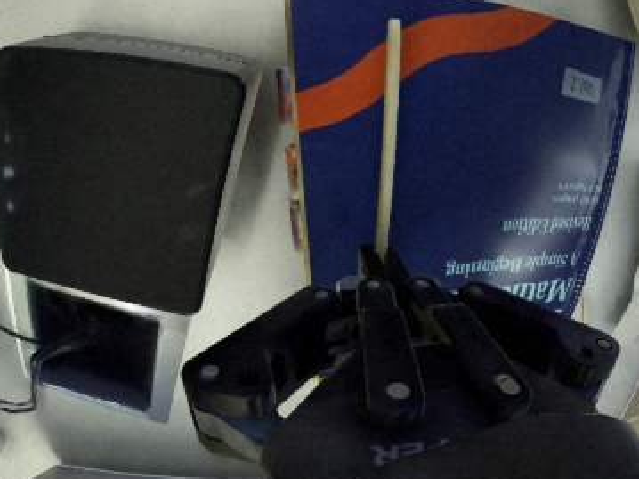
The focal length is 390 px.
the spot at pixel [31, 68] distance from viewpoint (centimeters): 12.1
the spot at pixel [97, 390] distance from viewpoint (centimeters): 31.1
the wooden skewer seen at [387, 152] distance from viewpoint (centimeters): 14.0
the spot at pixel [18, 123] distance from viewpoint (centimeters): 13.1
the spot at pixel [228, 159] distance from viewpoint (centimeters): 15.0
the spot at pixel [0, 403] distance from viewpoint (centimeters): 31.8
